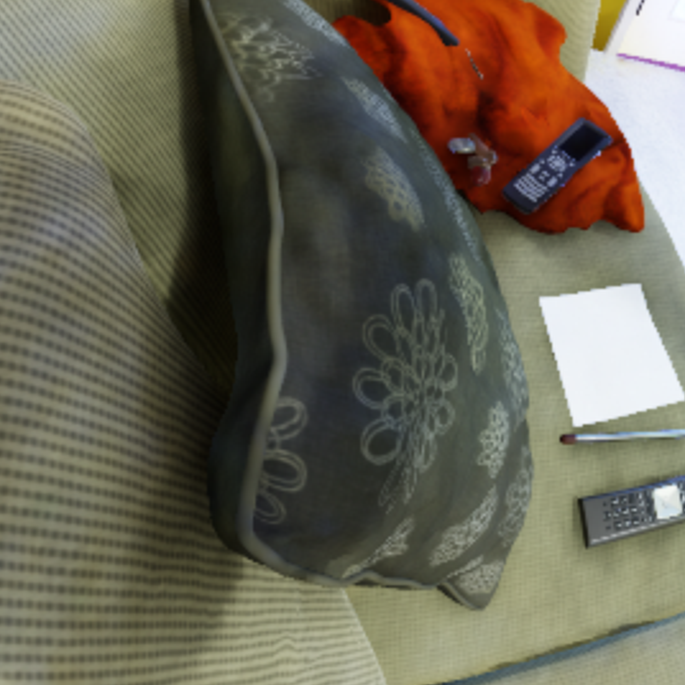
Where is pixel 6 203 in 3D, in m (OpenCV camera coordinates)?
(-0.126, -0.053, 0.190)

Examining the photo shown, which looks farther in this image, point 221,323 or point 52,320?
point 221,323

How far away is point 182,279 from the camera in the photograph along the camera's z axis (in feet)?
1.385

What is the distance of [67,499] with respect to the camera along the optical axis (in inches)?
7.06

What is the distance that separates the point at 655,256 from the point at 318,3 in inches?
23.35

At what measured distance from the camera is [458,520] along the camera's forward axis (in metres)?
0.371

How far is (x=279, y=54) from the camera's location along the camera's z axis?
31.7cm

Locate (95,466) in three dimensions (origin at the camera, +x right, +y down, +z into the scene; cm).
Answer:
(-8.8, 4.5, 19.4)

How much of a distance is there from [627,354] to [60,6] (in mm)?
674

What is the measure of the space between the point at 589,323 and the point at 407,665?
44.4cm

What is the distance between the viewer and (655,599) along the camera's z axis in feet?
1.783

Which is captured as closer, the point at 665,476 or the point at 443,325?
the point at 443,325

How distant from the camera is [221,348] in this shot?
0.508 m

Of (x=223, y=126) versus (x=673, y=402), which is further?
(x=673, y=402)

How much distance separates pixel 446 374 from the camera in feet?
0.976

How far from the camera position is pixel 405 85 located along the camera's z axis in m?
0.682

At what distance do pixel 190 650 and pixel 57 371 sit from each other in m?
0.132

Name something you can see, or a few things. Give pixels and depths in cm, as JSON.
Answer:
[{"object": "dark floral pillow", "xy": [348, 428], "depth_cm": 22.3}, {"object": "remote control", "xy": [645, 509], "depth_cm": 56.0}, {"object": "white paper sheet", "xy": [604, 333], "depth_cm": 67.2}]
